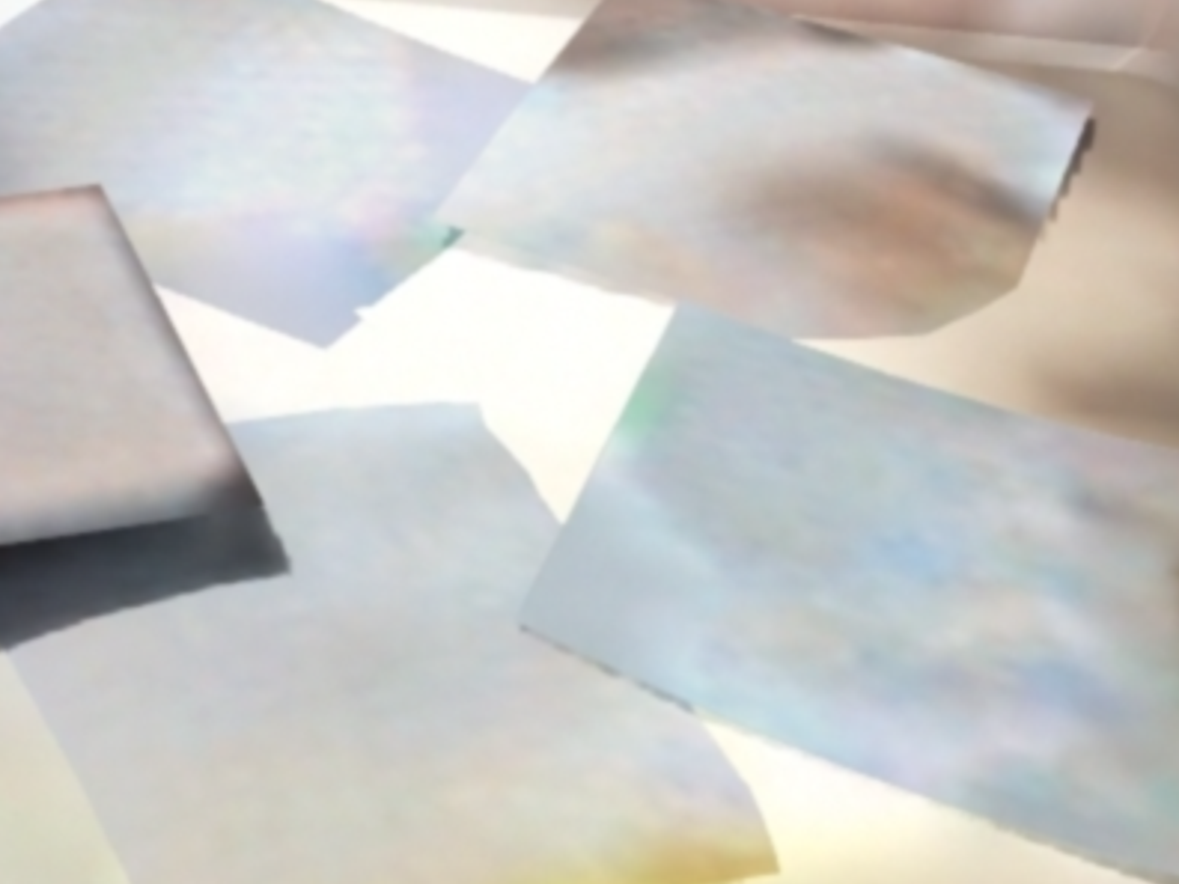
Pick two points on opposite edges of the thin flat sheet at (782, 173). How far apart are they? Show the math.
Physical size ≈ 4.7 cm
Edges: (521, 99), (1035, 246)
Apparent size = √((1035 − 521)² + (246 − 99)²) = 535 px
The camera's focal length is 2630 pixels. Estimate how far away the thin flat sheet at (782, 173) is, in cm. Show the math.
Depth = focal length × physical size / apparent size = 2630 × 4.7 / 535 = 23.1 cm
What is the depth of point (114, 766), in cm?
17.2
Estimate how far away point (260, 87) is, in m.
0.239
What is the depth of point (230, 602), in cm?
18.3
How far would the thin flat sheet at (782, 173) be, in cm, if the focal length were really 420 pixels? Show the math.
Depth = focal length × physical size / apparent size = 420 × 4.7 / 535 = 3.7 cm
